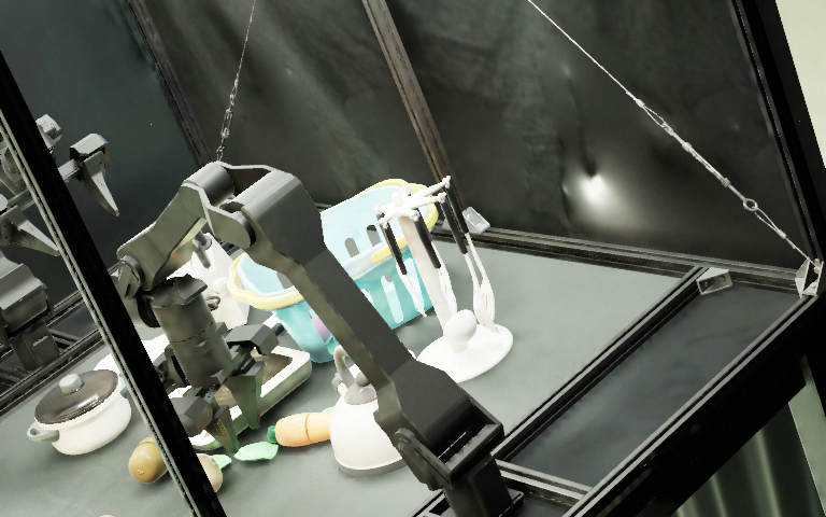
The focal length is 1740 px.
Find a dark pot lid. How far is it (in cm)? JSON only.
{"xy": [56, 406], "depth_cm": 217.1}
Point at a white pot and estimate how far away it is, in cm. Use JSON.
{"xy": [94, 421], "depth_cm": 216.0}
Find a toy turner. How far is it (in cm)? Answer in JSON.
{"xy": [488, 305], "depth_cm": 204.4}
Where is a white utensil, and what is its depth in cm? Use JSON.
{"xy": [468, 324], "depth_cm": 197.7}
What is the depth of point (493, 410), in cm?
191.2
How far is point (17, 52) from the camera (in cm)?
254.8
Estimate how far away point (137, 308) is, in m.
1.944
